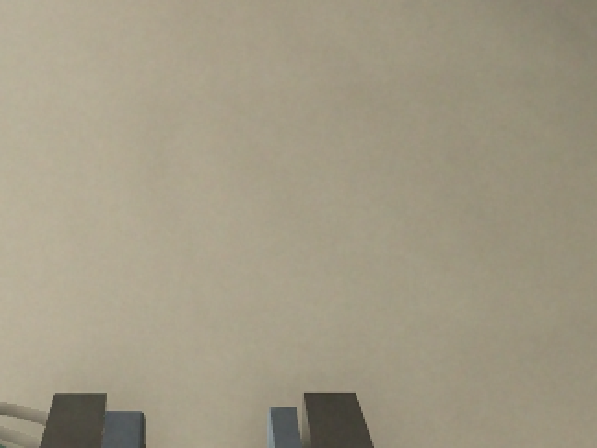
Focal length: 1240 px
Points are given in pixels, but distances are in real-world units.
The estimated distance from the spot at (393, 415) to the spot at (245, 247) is 25 mm.
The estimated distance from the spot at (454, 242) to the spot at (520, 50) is 23 mm.
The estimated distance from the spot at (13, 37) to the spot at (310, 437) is 66 mm.
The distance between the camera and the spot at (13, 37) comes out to 136 mm.
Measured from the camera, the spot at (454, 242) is 142 mm away.
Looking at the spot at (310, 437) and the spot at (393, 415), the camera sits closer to the spot at (310, 437).
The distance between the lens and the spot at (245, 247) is 138 mm.
